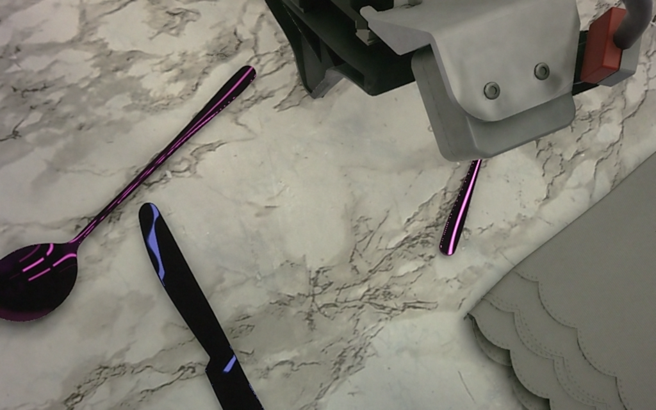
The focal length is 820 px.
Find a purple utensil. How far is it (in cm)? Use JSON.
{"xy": [30, 299], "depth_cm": 43.6}
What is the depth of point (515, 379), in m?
0.482
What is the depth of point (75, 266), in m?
0.451
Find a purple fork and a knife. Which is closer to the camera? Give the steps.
Purple fork: pixel (462, 209), depth ≈ 51.3 cm
Knife: pixel (231, 387), depth ≈ 44.8 cm
Depths: 44.8 < 51.3
Closer to the camera: knife
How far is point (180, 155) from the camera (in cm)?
49.0
